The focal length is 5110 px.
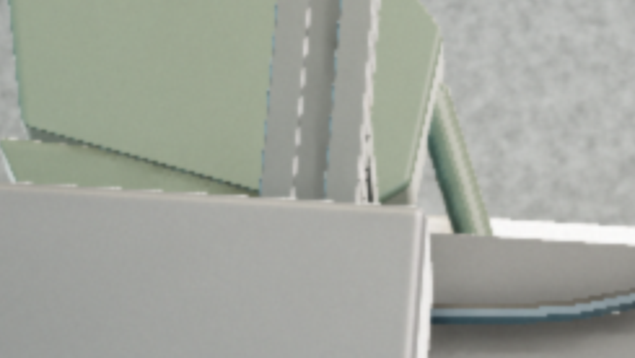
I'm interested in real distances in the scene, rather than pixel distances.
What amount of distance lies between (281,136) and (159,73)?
300 mm

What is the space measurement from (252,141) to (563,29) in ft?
1.878

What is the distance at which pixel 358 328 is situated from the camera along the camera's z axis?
4.743 feet

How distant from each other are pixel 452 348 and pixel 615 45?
878 mm

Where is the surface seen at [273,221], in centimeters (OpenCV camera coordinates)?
(-1.3, 1.2, 145.8)

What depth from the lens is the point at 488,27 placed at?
2.387 metres

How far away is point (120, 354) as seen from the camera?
1446 millimetres

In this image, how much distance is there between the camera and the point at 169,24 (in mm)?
1849

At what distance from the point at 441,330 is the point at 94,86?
354 mm

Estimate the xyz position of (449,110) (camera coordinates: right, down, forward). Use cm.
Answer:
(4.8, -2.5, 185.6)

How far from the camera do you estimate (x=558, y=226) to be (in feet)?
6.080

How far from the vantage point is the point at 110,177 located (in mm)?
1833

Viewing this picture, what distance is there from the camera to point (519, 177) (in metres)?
2.361

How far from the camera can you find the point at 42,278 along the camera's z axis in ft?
4.773

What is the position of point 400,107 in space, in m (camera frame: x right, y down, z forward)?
(0.030, -0.026, 1.834)

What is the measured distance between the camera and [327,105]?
5.104 feet

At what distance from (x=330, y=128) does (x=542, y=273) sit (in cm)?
8.1
